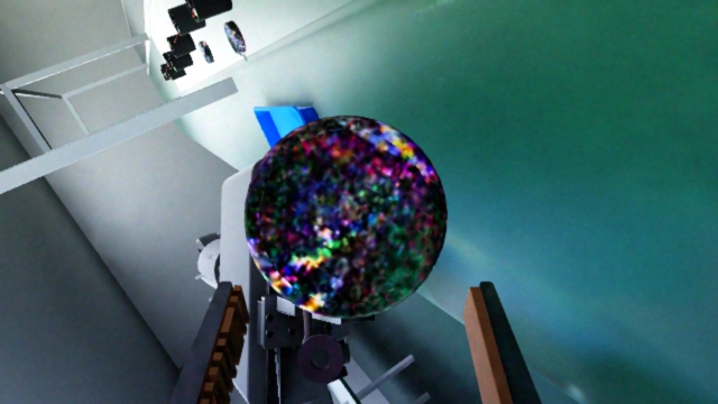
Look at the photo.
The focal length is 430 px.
Tell me how much farther the gripper must advance to line up with the speckled round disc seen at (316, 198). In inches, please. -> 1.5 in
How distant is point (715, 359) from the gripper fingertips? In inches, please. -> 13.4 in
How far do I shift left or right to line up with the speckled round disc seen at (316, 198)? In inches, please. -> left: 0.6 in
Is point (410, 71) further left than the gripper is? Answer yes or no. -> no
Along the approach direction, how far is point (361, 272) past the fingertips? In inches, please. -> 0.9 in
